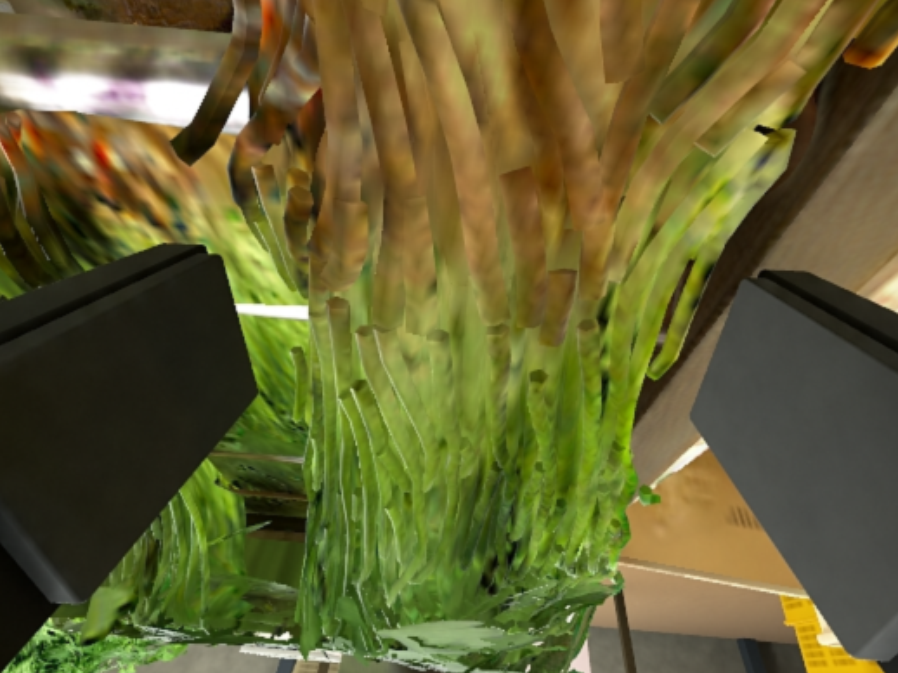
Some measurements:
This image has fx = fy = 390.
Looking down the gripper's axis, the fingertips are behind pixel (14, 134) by 1.1 inches.
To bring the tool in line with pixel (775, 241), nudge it right.
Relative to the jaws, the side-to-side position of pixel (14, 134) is 3.8 inches to the left.
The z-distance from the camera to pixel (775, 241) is 3.3 inches.
